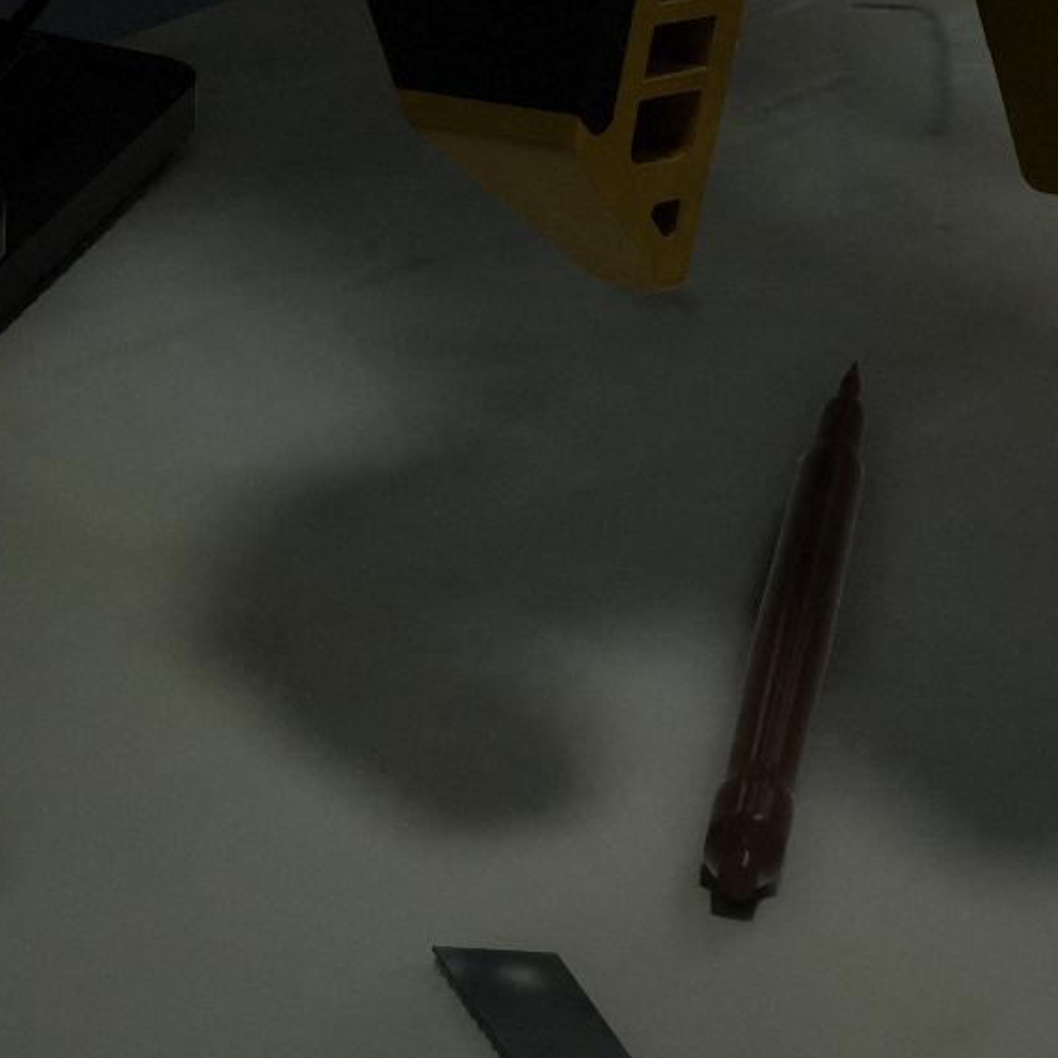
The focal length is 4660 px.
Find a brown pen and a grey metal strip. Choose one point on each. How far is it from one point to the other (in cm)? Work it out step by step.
Brown pen: pixel (783, 684), depth ~ 71.0 cm
Grey metal strip: pixel (518, 1016), depth ~ 64.7 cm
Offset across the image ~ 5.8 cm
Depth offset = 71.0 - 64.7 = 6.3 cm
Total distance = sqrt(offset across the image**2 + depth offset**2) = sqrt(5.8**2 + 6.3**2) = 8.6 cm
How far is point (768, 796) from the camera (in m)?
0.682
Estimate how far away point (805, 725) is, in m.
0.706
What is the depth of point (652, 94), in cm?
58.8
